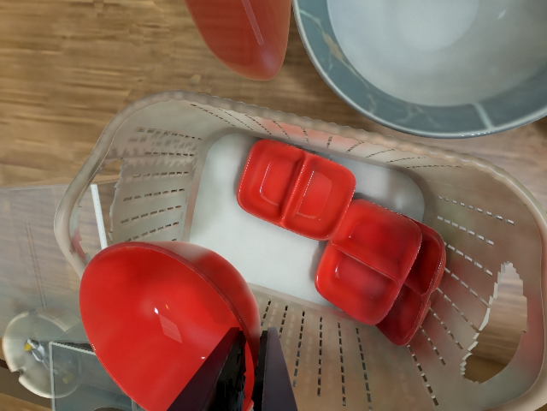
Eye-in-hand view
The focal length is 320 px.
farther one between the red sauce dish at pixel (x=361, y=278) and point (x=14, y=127): Point (x=14, y=127).
closest between point (x=99, y=318) and point (x=408, y=130): Point (x=99, y=318).
closest between point (x=195, y=57) and point (x=473, y=96): Point (x=473, y=96).
point (x=99, y=318)–the red sauce dish at pixel (x=361, y=278) distance: 18 cm.
3D distance between point (x=532, y=27) and point (x=408, y=130): 10 cm.
